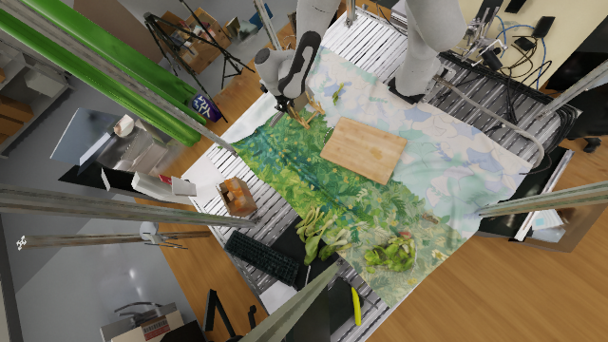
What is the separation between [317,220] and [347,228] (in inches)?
5.37

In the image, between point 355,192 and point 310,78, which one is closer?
point 355,192

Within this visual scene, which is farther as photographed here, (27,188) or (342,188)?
(342,188)

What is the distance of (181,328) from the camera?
1.538m

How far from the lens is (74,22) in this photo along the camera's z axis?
4.993ft

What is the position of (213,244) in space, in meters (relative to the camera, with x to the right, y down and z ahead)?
(-0.811, 0.658, 1.901)

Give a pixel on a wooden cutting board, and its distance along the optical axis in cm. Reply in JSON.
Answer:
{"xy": [370, 148], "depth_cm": 99.8}

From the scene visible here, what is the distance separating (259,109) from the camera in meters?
1.238

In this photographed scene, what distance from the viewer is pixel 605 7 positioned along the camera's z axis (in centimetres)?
95.9

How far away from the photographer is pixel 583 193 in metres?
0.415

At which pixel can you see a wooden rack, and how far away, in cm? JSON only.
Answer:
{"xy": [313, 104], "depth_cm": 114.5}

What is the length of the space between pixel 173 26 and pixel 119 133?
1081mm

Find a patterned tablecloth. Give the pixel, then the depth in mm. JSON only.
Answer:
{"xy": [441, 156], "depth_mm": 925}

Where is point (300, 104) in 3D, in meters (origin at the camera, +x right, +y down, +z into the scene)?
(-0.018, -0.357, 1.135)

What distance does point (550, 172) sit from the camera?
117.6 centimetres

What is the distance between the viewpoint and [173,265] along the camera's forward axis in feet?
6.372

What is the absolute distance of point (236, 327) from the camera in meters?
1.656

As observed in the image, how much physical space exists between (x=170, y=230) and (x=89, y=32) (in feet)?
5.611

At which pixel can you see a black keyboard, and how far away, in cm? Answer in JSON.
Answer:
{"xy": [254, 257], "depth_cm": 98.7}

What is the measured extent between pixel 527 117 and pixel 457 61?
38.7 centimetres

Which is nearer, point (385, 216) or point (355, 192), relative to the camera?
point (385, 216)
